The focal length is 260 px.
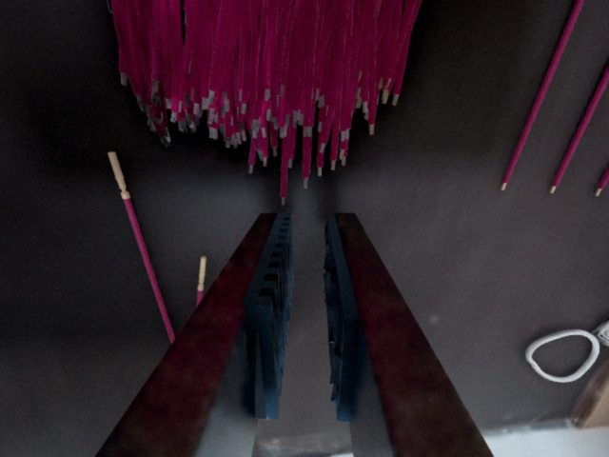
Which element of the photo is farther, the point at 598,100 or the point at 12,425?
the point at 12,425

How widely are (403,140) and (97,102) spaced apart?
0.10 metres

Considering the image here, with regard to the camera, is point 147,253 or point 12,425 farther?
point 12,425

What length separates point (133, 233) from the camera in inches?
3.90

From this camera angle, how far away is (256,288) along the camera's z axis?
39 mm

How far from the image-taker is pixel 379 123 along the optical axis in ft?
0.30

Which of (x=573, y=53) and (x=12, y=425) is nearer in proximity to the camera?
(x=573, y=53)

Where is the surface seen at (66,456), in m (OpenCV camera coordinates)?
(-0.135, 0.129, 0.147)

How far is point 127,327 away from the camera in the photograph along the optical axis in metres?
0.12

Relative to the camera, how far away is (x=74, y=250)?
100mm

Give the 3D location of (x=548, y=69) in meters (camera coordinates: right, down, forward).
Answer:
(0.082, -0.053, 0.087)

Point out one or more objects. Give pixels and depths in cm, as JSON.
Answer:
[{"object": "white rubber band", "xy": [541, 373], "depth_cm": 15.0}, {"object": "thin magenta rod", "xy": [591, 109], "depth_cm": 9.3}]

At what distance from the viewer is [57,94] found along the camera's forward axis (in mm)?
80

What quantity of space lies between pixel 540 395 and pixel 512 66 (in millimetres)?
194

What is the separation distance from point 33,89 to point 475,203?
15.8cm

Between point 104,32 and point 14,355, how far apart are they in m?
0.14

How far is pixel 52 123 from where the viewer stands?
8.2 cm

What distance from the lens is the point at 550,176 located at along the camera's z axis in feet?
0.34
